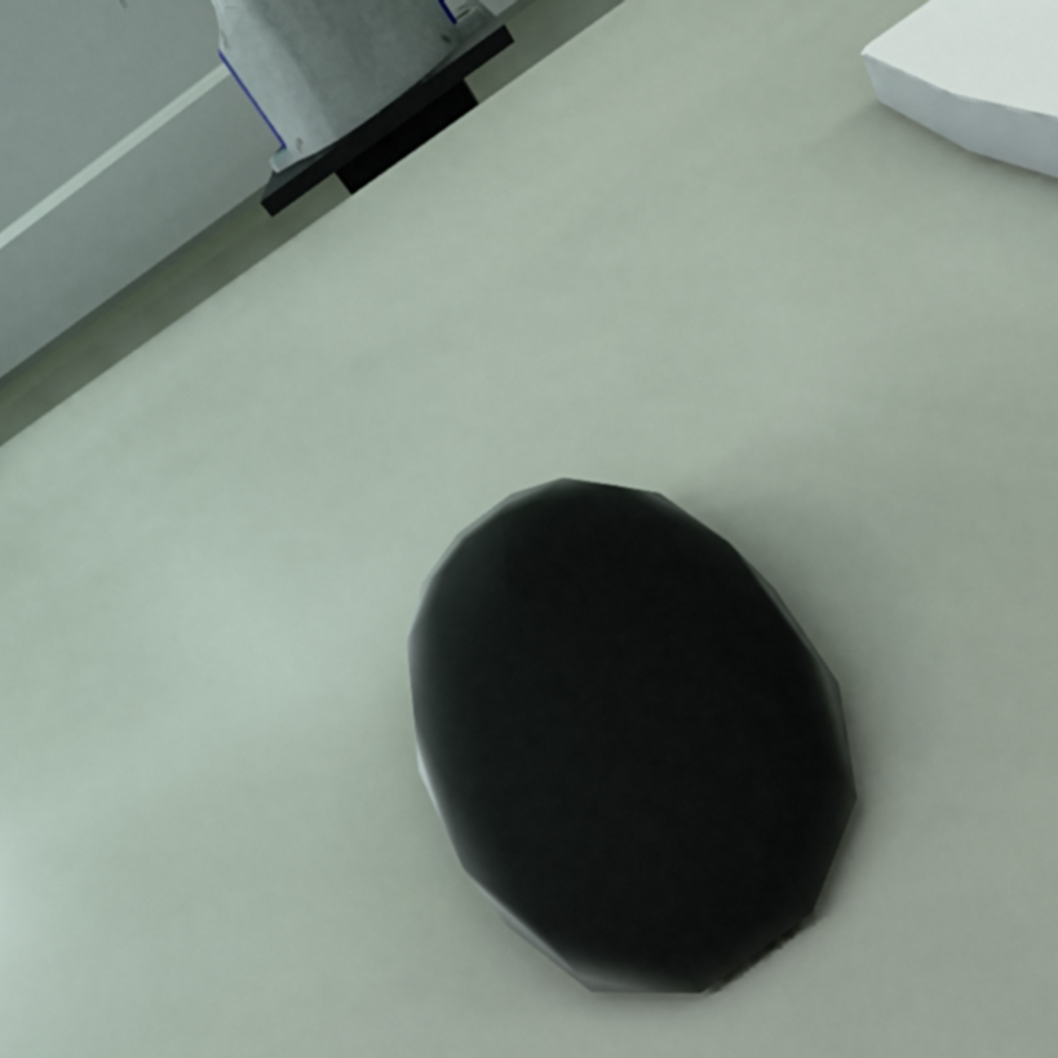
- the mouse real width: 5.2 centimeters
